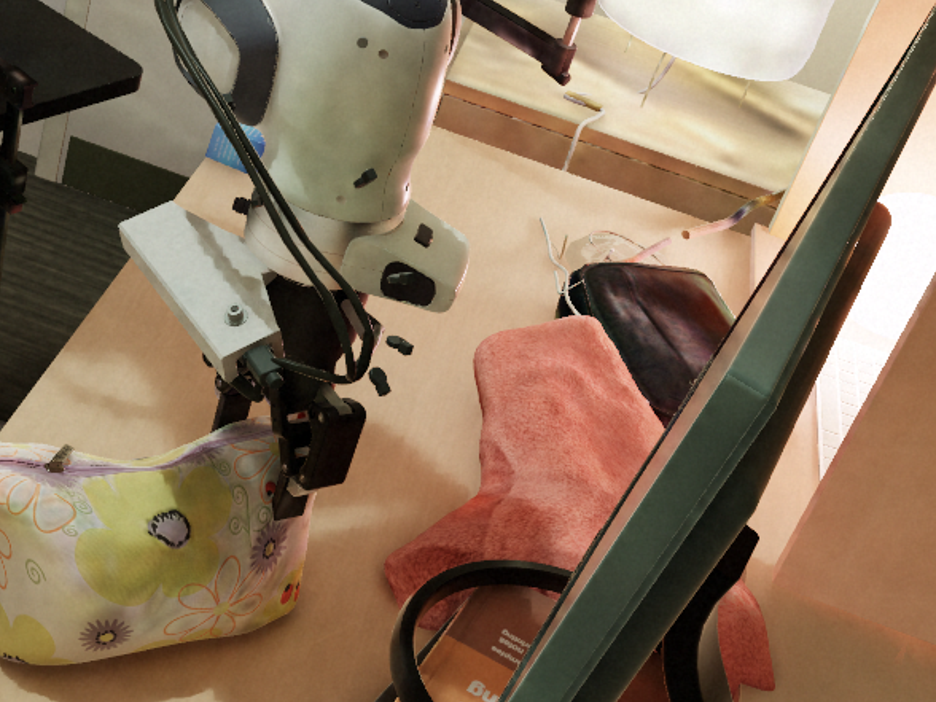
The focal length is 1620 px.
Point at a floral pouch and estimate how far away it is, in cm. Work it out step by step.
Position in the image: (159, 521)
Edges: (139, 458), (157, 647)
Apparent span = sqrt((157 - 139)**2 + (647 - 458)**2) = 190 px
Real span ~ 11.7 cm
Depth = focal length * real span / apparent span = 1620 * 11.7 / 190 = 99.8 cm
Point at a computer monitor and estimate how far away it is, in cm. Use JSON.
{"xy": [686, 513], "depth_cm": 56.4}
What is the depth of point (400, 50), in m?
0.834
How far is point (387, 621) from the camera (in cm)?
109.1
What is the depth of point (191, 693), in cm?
99.3
